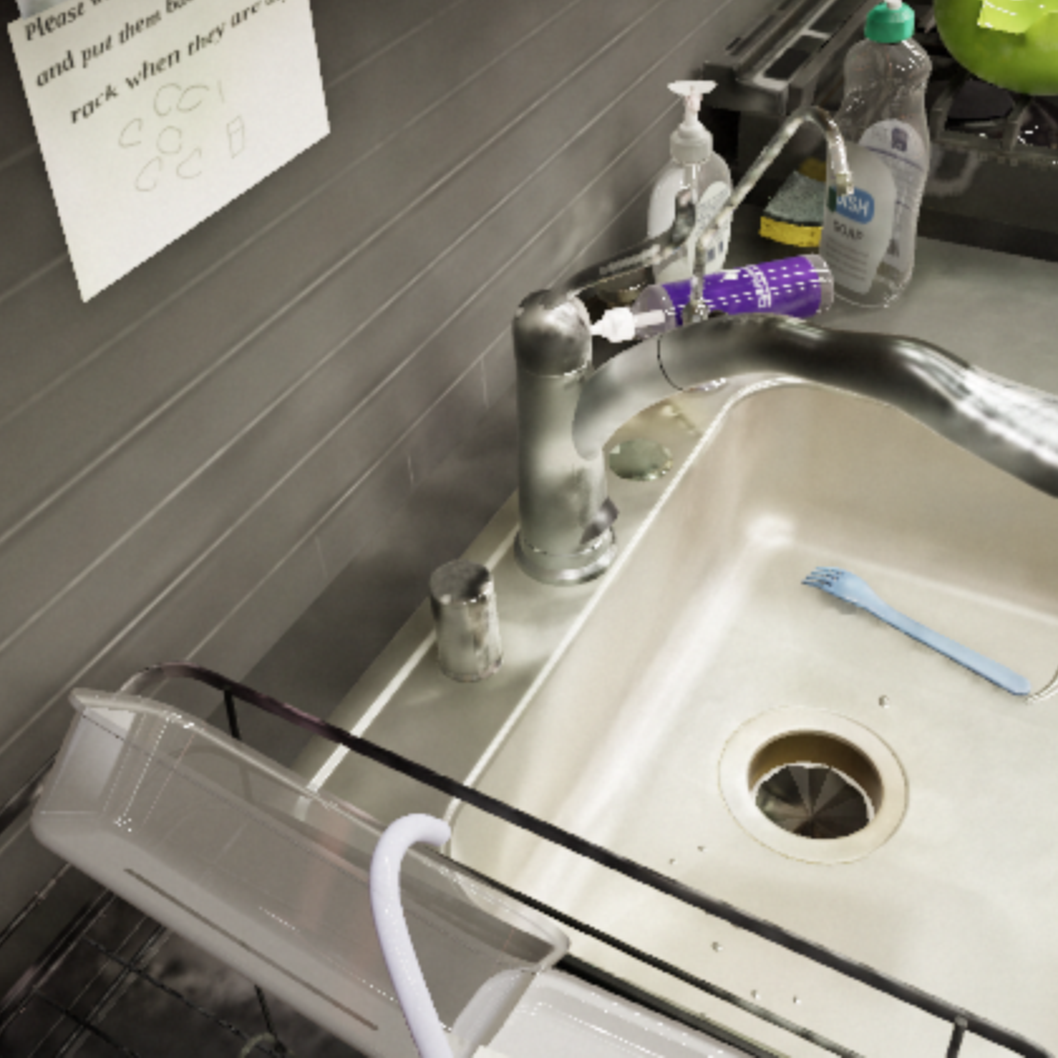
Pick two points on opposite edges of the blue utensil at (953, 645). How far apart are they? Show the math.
Physical size ≈ 16.8 cm
Endpoints: (814, 571), (1030, 686)
Size in the image = √((1030 - 814)² + (686 - 571)²) = 245 px
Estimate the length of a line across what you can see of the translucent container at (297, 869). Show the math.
Physical size ≈ 18.9 cm
Endpoints: (70, 724), (513, 1008)
Size in the image = √((513 - 70)² + (1008 - 724)²) = 526 px
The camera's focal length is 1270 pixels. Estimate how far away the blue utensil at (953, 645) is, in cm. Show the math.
Distance = focal length · physical size / size in the image = 1270 · 16.8 / 245 = 87.1 cm
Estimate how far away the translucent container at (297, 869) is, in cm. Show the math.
Distance = focal length · physical size / size in the image = 1270 · 18.9 / 526 = 45.6 cm
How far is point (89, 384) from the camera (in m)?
0.560
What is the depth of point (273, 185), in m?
0.635
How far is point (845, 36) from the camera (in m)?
1.126
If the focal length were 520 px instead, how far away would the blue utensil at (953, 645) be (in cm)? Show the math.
Distance = focal length · physical size / size in the image = 520 · 16.8 / 245 = 35.7 cm
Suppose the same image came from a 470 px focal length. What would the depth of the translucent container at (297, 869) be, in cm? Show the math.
Distance = focal length · physical size / size in the image = 470 · 18.9 / 526 = 16.9 cm
